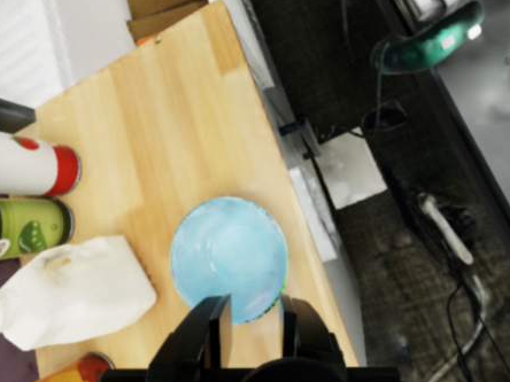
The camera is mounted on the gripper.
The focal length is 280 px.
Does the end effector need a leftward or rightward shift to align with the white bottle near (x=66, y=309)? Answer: Left
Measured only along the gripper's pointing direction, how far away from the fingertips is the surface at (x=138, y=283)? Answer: 5.6 centimeters
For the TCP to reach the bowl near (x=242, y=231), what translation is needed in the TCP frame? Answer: Left by 1.2 centimeters, up by 3.1 centimeters, forward by 5.3 centimeters
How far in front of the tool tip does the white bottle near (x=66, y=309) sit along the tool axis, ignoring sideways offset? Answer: 1.3 centimeters
